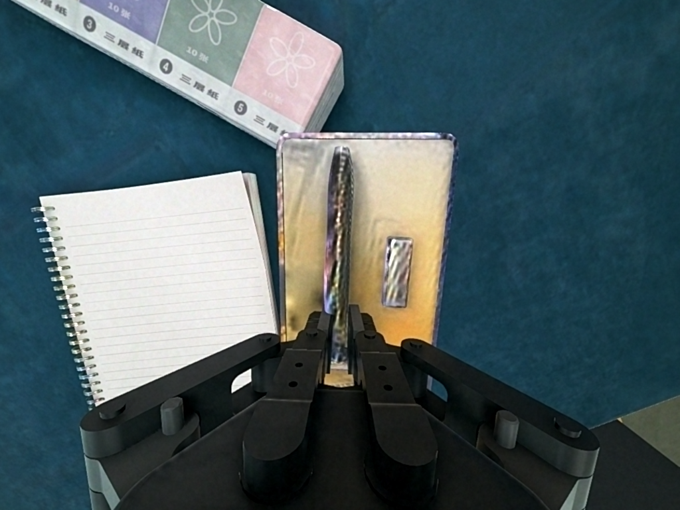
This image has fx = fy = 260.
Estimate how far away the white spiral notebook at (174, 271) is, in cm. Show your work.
Real span ~ 19.7 cm
Opposite edges: (58, 305), (266, 245)
Apparent span = sqrt((266 - 58)**2 + (305 - 245)**2) = 216 px
Depth = focal length * real span / apparent span = 260 * 19.7 / 216 = 23.7 cm
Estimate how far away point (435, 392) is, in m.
0.24
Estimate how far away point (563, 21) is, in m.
0.19
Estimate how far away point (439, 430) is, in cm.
6.4
